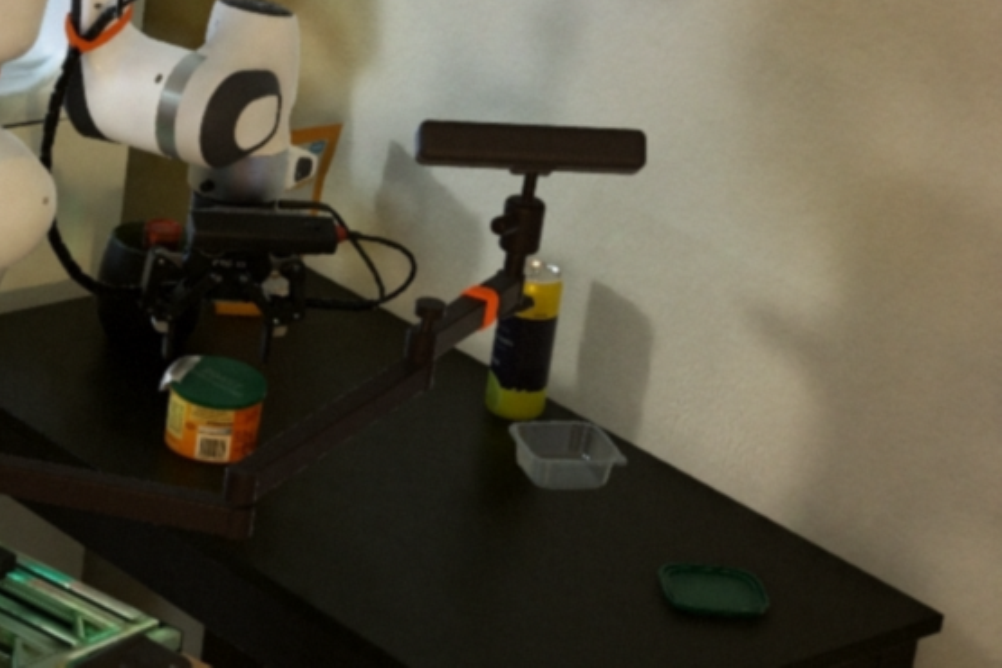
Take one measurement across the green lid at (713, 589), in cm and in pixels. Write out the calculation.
Real span ≈ 9.4 cm
Opposite edges: (661, 584), (765, 595)
Span in the image = sqrt((765 - 661)^2 + (595 - 584)^2) = 105 px
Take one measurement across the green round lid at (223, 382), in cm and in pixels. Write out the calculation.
Real span ≈ 9.1 cm
Opposite edges: (170, 382), (267, 382)
Span in the image = 267 - 170 = 97 px
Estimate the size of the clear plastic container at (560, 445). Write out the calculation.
Real span ≈ 9.8 cm
Opposite edges: (516, 454), (622, 454)
Span in the image = 622 - 516 = 106 px
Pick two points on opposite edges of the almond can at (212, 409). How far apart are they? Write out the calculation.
Real span ≈ 8.4 cm
Opposite edges: (168, 404), (259, 416)
Span in the image = sqrt((259 - 168)^2 + (416 - 404)^2) = 92 px
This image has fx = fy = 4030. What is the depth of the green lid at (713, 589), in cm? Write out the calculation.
Depth = focal length * real span / span in the image = 4030 * 9.4 / 105 = 360.8 cm
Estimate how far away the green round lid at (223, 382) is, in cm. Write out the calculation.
Depth = focal length * real span / span in the image = 4030 * 9.1 / 97 = 378.1 cm
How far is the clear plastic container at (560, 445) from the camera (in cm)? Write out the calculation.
Depth = focal length * real span / span in the image = 4030 * 9.8 / 106 = 372.6 cm
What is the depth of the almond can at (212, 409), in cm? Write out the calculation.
Depth = focal length * real span / span in the image = 4030 * 8.4 / 92 = 368.0 cm
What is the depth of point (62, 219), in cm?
408.9
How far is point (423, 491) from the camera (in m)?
3.656
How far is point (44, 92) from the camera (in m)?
4.014
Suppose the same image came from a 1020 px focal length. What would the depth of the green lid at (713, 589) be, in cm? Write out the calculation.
Depth = focal length * real span / span in the image = 1020 * 9.4 / 105 = 91.3 cm
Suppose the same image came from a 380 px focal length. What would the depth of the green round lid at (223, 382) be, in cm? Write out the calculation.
Depth = focal length * real span / span in the image = 380 * 9.1 / 97 = 35.6 cm
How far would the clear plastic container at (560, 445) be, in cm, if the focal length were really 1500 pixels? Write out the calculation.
Depth = focal length * real span / span in the image = 1500 * 9.8 / 106 = 138.7 cm
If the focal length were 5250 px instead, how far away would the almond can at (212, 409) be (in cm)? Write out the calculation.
Depth = focal length * real span / span in the image = 5250 * 8.4 / 92 = 479.3 cm
